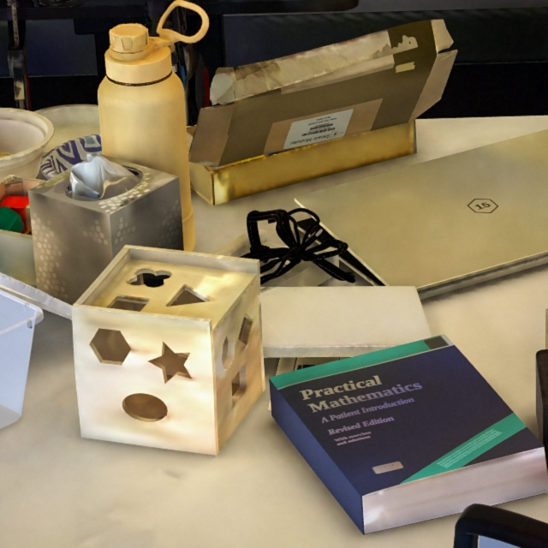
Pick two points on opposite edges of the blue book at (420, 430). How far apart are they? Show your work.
Physical size ≈ 19.6 cm
Endpoints: (305, 459), (510, 409)
Apparent size = √((510 - 305)² + (459 - 409)²) = 211 px
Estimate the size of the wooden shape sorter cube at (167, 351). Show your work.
Physical size ≈ 19.7 cm
Endpoints: (157, 447), (179, 250)
Apparent size = √((179 - 157)² + (447 - 250)²) = 198 px
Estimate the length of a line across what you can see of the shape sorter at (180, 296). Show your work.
Physical size ≈ 13.1 cm
Endpoints: (106, 287), (236, 303)
Apparent size = √((236 - 106)² + (303 - 287)²) = 131 px
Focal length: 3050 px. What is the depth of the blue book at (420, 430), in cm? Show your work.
Depth = focal length × physical size / apparent size = 3050 × 19.6 / 211 = 283.3 cm
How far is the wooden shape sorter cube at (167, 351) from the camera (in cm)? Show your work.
Depth = focal length × physical size / apparent size = 3050 × 19.7 / 198 = 303.5 cm
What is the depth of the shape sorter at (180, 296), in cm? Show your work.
Depth = focal length × physical size / apparent size = 3050 × 13.1 / 131 = 305.0 cm
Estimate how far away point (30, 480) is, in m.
2.84
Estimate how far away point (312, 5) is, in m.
3.52
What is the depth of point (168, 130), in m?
3.17
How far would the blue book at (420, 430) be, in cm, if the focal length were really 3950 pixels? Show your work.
Depth = focal length × physical size / apparent size = 3950 × 19.6 / 211 = 366.9 cm
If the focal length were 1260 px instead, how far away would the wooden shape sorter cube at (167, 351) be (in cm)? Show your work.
Depth = focal length × physical size / apparent size = 1260 × 19.7 / 198 = 125.4 cm
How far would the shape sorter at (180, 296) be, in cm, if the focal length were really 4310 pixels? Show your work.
Depth = focal length × physical size / apparent size = 4310 × 13.1 / 131 = 431.0 cm
